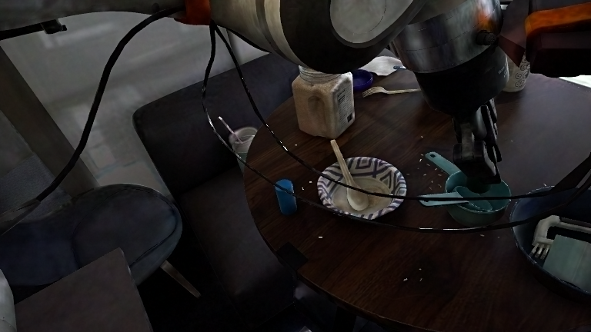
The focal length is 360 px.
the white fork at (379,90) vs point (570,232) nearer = Point (570,232)
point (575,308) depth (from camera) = 44.6 centimetres
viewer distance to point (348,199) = 61.8 centimetres
